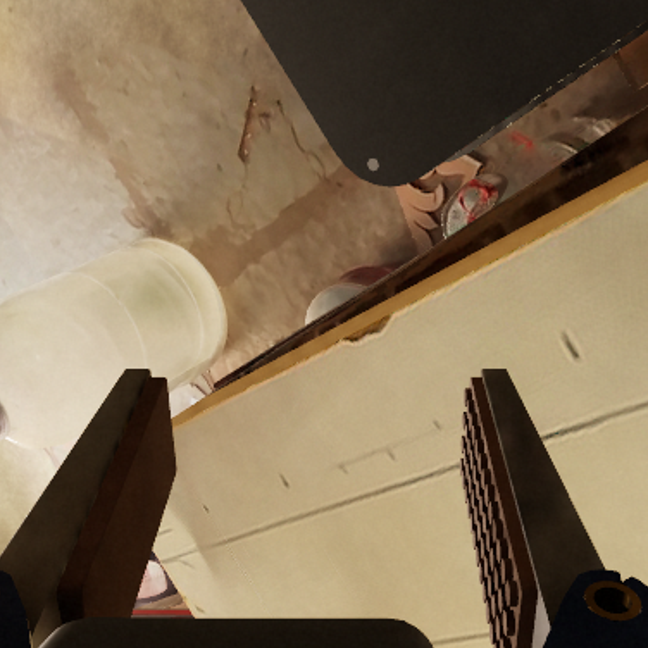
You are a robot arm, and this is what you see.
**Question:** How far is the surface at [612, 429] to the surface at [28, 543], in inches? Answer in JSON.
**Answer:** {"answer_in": 5.7}

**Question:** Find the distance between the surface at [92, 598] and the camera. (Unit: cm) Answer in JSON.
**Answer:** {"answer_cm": 11.0}

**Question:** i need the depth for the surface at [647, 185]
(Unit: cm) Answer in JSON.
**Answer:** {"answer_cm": 18.4}

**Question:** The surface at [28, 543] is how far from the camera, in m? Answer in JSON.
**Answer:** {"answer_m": 0.112}

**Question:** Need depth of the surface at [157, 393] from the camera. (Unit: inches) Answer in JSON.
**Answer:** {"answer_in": 5.8}

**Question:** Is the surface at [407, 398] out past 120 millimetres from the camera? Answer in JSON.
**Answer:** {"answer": true}

